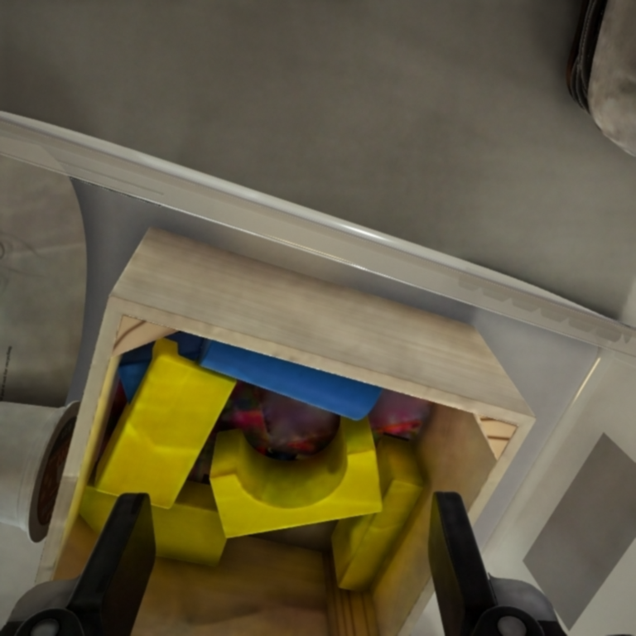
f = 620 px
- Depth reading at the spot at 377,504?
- 233 mm
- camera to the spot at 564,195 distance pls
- 233 mm
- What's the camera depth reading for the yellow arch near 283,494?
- 236 mm
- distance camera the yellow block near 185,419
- 219 mm
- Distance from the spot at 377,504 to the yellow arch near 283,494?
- 36 mm
